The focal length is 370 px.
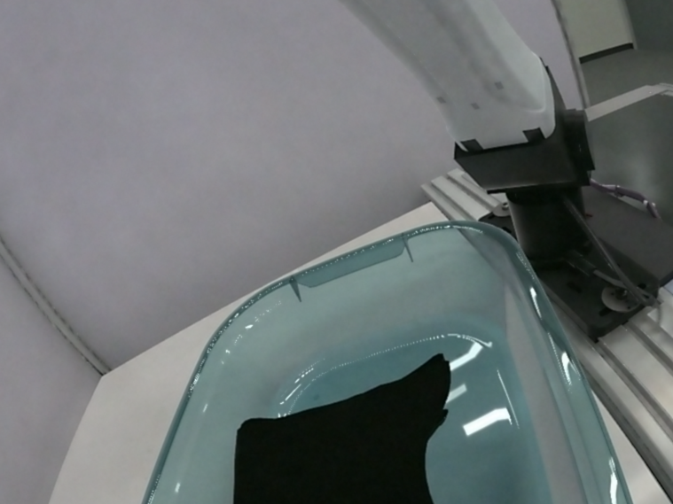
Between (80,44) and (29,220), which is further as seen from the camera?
(29,220)

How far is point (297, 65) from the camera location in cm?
47.7

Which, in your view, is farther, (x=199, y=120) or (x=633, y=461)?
(x=199, y=120)

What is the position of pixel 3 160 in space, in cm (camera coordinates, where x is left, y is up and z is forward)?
(61.2, 17.6, 46.6)

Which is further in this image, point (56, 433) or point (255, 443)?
point (56, 433)

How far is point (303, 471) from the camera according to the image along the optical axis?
8.2 centimetres

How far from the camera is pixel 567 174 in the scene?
191 millimetres

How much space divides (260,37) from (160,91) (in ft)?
0.541

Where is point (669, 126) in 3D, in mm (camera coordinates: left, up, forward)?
(-468, 197, 352)

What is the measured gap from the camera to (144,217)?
1.805ft

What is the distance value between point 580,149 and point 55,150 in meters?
0.696

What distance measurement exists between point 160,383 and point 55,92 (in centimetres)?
49.0

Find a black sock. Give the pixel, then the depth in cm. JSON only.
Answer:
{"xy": [312, 479], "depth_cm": 7.9}

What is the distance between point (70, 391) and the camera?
0.554 m

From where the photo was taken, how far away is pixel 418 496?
71 mm

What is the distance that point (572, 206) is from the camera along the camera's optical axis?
216mm

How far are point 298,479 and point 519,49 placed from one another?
0.681 feet

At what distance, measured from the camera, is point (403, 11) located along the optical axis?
12.2 centimetres
